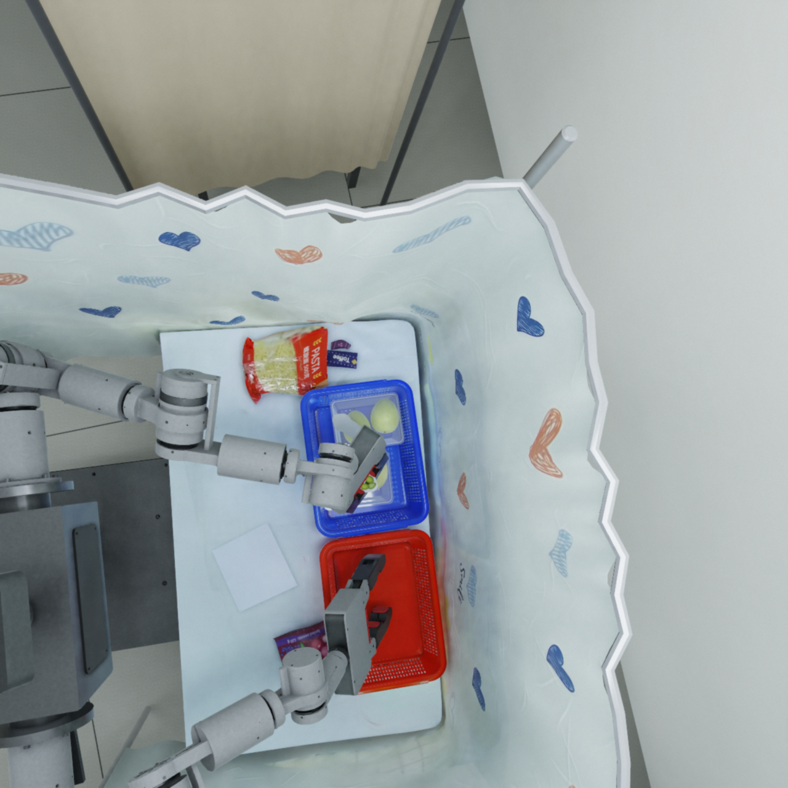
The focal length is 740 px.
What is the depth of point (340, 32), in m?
1.584
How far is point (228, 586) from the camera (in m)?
1.774
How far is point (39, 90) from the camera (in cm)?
258.6
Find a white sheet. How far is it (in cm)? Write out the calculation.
Pixel: (241, 569)
Edges: (239, 536), (268, 598)
Apparent span = sqrt((268 - 239)^2 + (598 - 536)^2) = 68 px
Physical span: about 16.4 cm
Distance from the camera = focal length * physical span / apparent span = 740 * 16.4 / 68 = 178.5 cm
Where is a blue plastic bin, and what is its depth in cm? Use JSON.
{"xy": [401, 493], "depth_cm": 186.0}
